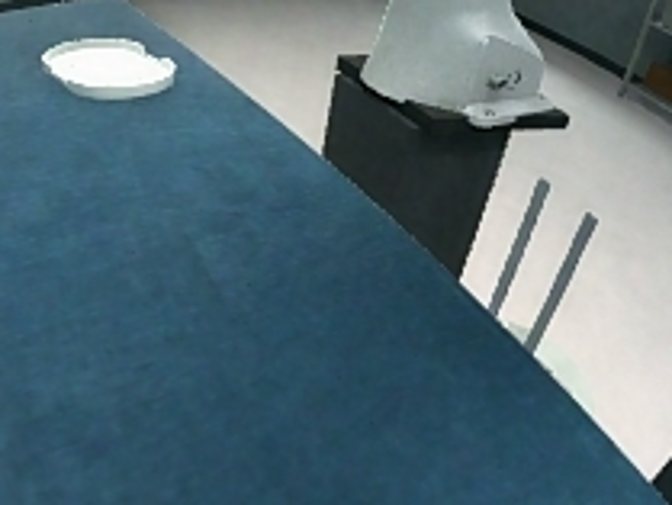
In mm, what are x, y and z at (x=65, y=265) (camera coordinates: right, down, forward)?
(-158, 3, 356)

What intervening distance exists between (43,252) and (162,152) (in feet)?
0.49

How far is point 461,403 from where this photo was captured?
1.040 feet

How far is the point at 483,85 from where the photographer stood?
0.62 meters

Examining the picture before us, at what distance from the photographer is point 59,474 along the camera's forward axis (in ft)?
0.79

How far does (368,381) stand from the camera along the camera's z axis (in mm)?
319

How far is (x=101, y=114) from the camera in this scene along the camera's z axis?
0.53 m

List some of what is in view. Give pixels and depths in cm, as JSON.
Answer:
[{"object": "white oval plate", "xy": [94, 72], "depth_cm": 60.6}]

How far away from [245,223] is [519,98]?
1.292 feet

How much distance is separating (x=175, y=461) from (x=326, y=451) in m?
0.07

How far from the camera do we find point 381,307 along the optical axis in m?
0.37

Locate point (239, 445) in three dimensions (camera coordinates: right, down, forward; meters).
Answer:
(-0.043, 0.085, 0.272)

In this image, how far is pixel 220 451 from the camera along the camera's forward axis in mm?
267

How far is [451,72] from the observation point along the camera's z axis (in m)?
0.60

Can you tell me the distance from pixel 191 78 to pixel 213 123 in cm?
11.3

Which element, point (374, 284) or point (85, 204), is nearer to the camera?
point (374, 284)
